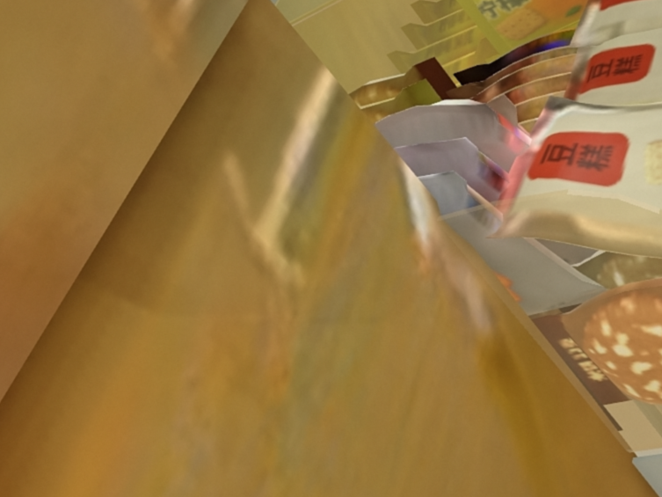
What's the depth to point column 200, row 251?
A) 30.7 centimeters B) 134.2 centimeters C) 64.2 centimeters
A)

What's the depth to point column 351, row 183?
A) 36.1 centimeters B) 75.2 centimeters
A)

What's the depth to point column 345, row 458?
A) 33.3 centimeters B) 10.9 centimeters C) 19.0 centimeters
A)

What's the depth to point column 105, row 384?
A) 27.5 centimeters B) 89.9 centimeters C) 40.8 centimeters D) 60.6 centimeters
A)

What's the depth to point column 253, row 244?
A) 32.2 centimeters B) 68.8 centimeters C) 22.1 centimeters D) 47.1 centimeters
A)

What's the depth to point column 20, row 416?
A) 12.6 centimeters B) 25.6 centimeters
B)

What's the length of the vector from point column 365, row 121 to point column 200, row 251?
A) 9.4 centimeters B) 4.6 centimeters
A)

